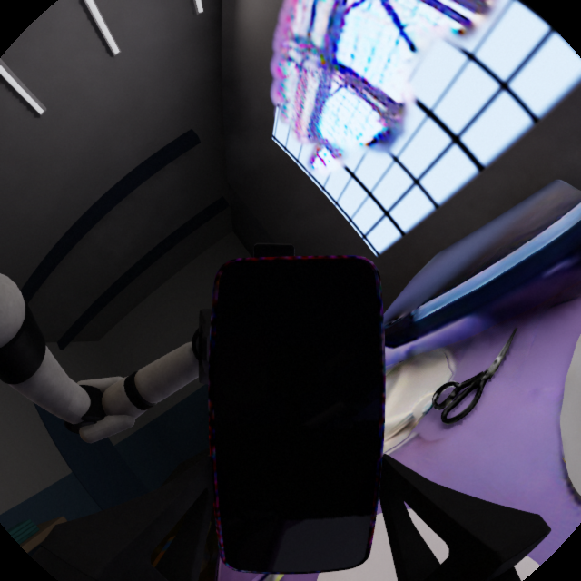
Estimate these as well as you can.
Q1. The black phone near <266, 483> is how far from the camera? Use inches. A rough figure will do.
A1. Maybe 3in.

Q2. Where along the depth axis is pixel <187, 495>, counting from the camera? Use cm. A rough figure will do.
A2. Depth: 6cm.

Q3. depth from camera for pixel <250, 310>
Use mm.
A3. Pixel <250, 310> sits about 103mm away.

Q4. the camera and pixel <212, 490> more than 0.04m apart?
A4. Yes.

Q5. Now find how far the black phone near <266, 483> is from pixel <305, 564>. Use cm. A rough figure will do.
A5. About 5cm.

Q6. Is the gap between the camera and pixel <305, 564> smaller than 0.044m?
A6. No.

